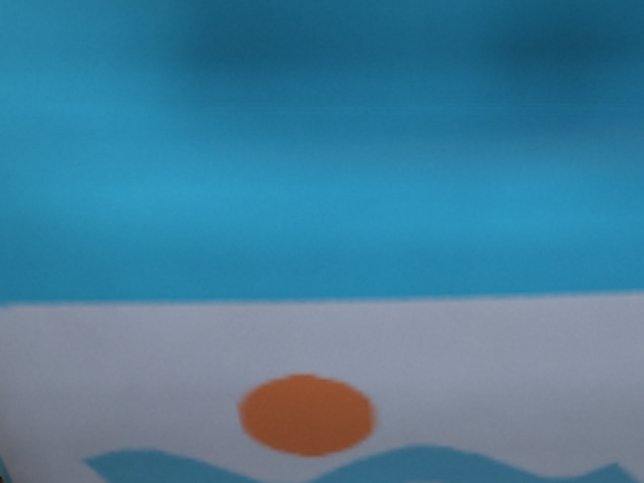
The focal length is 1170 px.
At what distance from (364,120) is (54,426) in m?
0.028

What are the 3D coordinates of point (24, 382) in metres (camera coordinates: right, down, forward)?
(-0.016, 0.008, 0.065)

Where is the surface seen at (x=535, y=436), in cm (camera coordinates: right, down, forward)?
(1.2, 1.1, 6.6)

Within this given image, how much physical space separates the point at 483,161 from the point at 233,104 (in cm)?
1.1

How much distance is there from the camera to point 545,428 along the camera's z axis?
0.065 meters

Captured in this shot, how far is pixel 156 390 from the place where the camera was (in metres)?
0.065

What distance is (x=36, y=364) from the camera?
6.4 centimetres

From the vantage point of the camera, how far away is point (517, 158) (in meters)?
0.053

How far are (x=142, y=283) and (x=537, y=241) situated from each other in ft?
0.065

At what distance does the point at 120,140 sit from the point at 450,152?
0.048 ft

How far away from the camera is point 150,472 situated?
0.070 meters

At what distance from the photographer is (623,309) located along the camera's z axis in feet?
0.193

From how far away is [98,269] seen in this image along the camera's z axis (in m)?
0.059

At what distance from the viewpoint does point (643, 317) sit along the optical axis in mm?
59

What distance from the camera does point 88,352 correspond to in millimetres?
63

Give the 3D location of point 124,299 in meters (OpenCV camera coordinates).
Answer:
(-0.010, 0.003, 0.060)
